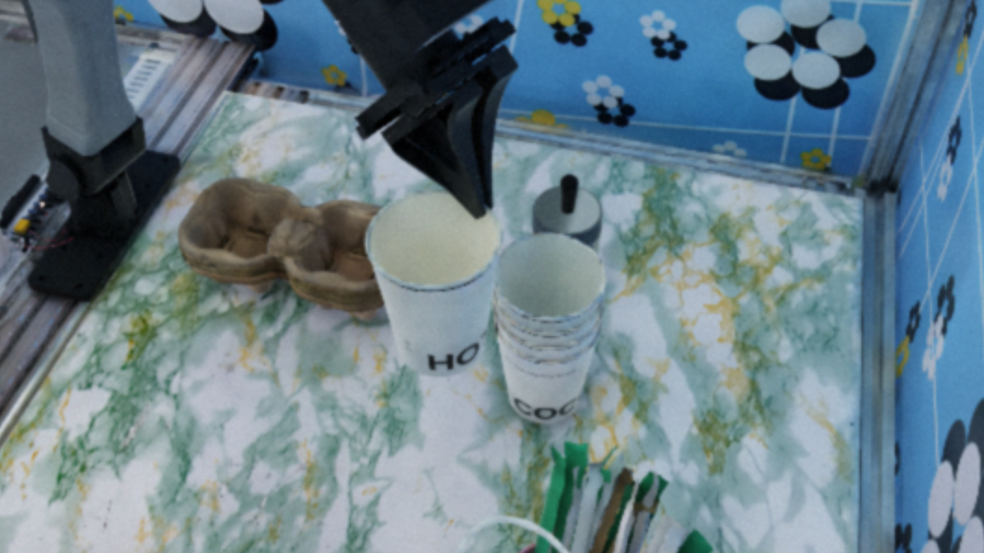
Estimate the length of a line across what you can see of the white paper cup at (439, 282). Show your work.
True span ≈ 7.7 cm
Opposite edges: (375, 272), (491, 291)
Span in pixels = √((491 - 375)² + (291 - 272)²) = 118 px
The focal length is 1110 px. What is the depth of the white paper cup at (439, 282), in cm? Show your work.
Distance from the camera = focal length × true span / span in pixels = 1110 × 7.7 / 118 = 72.4 cm
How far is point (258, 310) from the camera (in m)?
1.050
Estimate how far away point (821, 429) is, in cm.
94.0
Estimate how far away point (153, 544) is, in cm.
88.0
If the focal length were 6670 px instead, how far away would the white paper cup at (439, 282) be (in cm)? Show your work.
Distance from the camera = focal length × true span / span in pixels = 6670 × 7.7 / 118 = 435.2 cm
